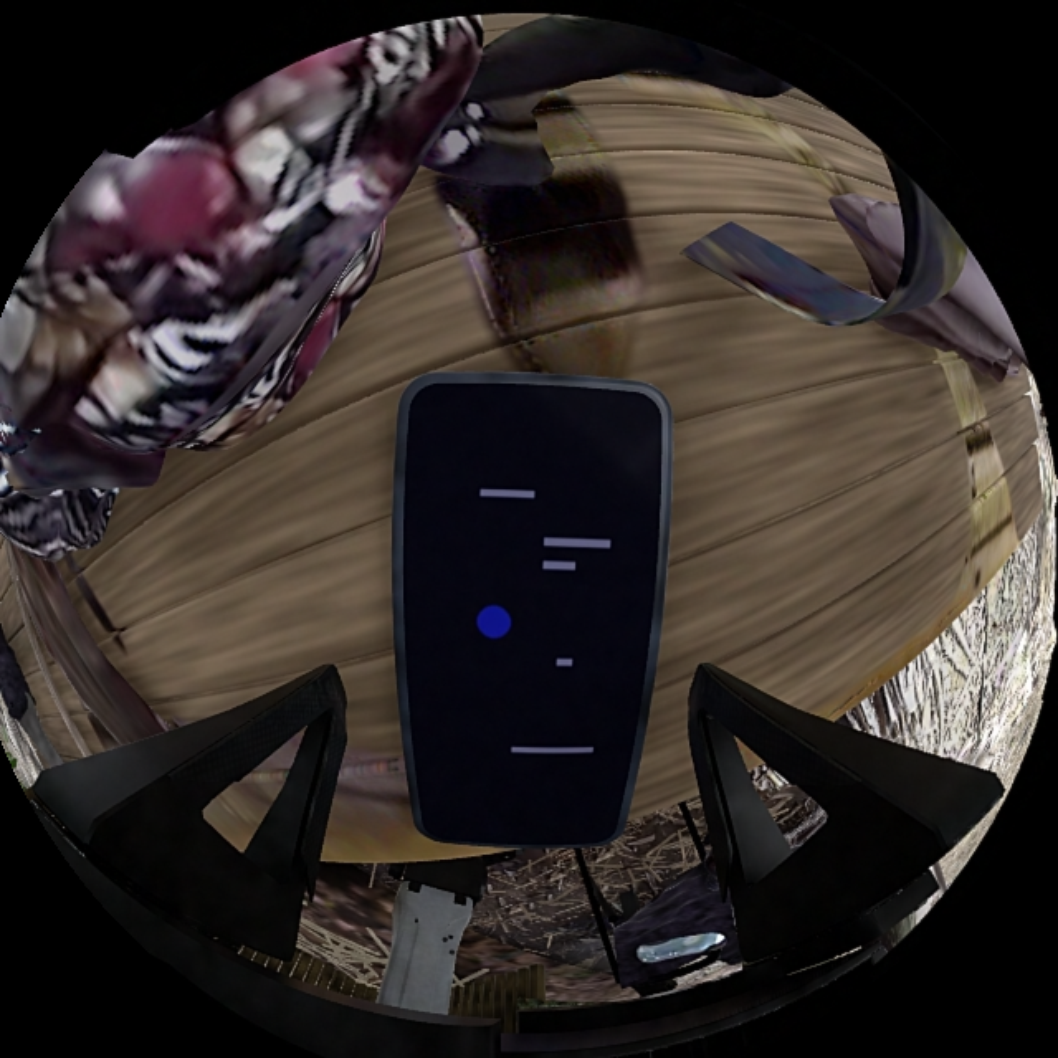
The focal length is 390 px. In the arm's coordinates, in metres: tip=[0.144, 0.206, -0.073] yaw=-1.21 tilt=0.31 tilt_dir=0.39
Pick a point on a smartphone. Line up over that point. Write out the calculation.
Smartphone: at (564, 533)
Spot straight below the gripper: (514, 670)
Offset right in the picture ≈ 0.015 m
Offset up in the picture ≈ 0.039 m
Picture right, in the arm's axes = (cos(yaw), sin(yaw)) = (cos(-1.21), sin(-1.21)) = (0.353, -0.936)
Picture up, in the arm's axes = (-sin(yaw), cos(yaw)) = (0.936, 0.353)
Move = offset right × picture right + offset up × picture up = 0.015 × (0.353, -0.936) + 0.039 × (0.936, 0.353) = (0.042, 0.000) m
Target = tip + move = (0.144, 0.206) + (0.042, 0.000) = (0.186, 0.206) m
Length of the move = √(0.042² + 0.000²) = 0.042 m
Lined up before the move (within 0.02 m)? 0.042 ≥ 0.02, so no
